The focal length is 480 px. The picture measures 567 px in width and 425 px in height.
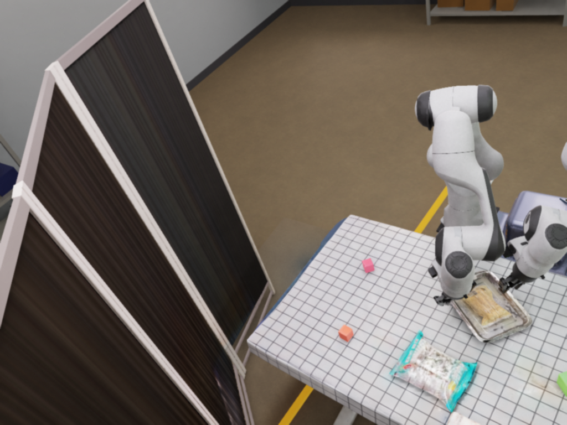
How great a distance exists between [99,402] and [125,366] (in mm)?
173

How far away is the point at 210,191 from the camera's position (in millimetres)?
2129

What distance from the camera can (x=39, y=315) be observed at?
31.04 inches

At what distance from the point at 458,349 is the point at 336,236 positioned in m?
0.676

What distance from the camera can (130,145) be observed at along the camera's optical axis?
1638 millimetres

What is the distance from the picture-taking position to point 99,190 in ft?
4.418

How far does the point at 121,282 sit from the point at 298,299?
0.768m

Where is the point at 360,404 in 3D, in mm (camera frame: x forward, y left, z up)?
(1489, -238, -596)

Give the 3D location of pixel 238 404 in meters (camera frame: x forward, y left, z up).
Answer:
(2.100, 0.195, -0.839)

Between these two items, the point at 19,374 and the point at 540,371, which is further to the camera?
the point at 540,371

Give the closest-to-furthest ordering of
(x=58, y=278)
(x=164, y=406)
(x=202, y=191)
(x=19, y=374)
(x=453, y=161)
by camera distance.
1. (x=19, y=374)
2. (x=58, y=278)
3. (x=164, y=406)
4. (x=453, y=161)
5. (x=202, y=191)

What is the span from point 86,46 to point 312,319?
116.4 centimetres

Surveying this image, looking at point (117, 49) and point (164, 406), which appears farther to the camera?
point (117, 49)

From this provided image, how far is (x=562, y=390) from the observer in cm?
134.6

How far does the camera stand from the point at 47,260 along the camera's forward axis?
879 mm

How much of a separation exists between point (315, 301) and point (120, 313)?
853 mm

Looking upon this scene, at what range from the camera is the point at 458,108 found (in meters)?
1.316

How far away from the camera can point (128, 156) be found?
1.634 meters

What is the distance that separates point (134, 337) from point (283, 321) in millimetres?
712

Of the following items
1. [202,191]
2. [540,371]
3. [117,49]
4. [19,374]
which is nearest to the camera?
[19,374]

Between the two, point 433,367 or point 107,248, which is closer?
point 107,248

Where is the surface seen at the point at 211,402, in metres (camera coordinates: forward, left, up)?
(1.654, 0.247, -0.655)

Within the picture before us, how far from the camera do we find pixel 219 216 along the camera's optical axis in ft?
7.238
